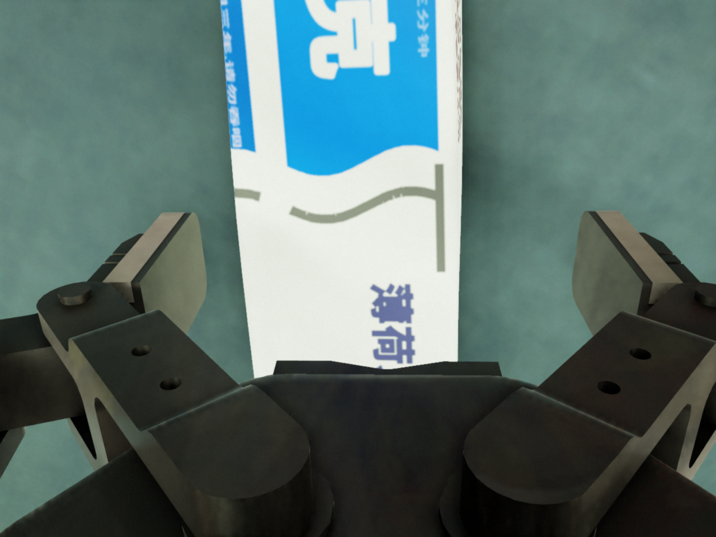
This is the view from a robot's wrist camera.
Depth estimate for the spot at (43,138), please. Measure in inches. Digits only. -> 8.1
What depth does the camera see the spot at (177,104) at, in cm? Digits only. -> 19.9
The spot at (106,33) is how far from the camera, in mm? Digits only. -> 191
